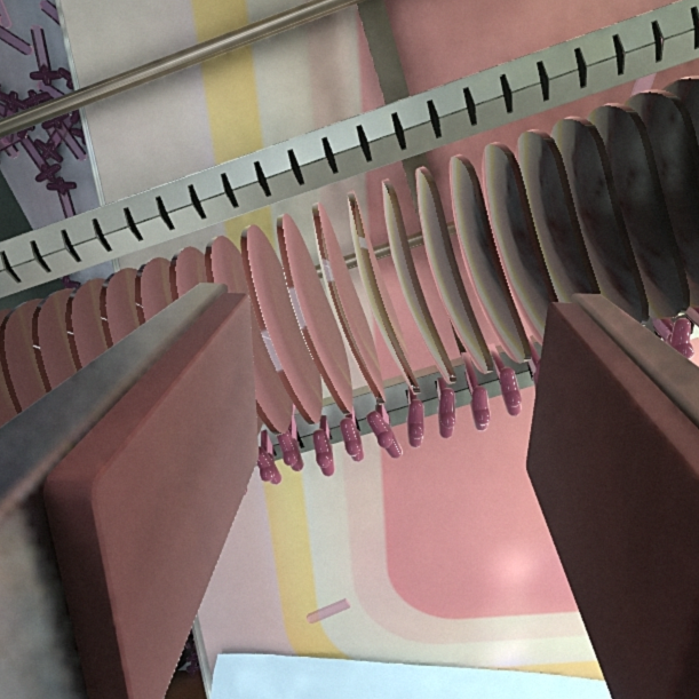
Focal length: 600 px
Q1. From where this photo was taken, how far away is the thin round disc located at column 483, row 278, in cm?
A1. About 16 centimetres

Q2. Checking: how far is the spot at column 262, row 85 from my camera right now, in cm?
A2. About 22 centimetres

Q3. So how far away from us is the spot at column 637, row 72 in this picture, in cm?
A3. About 17 centimetres

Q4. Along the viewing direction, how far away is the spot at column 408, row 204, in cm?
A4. About 24 centimetres

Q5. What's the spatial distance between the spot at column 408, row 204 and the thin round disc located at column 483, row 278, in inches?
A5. About 3 inches

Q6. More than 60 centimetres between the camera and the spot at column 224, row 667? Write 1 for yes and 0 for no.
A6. 0

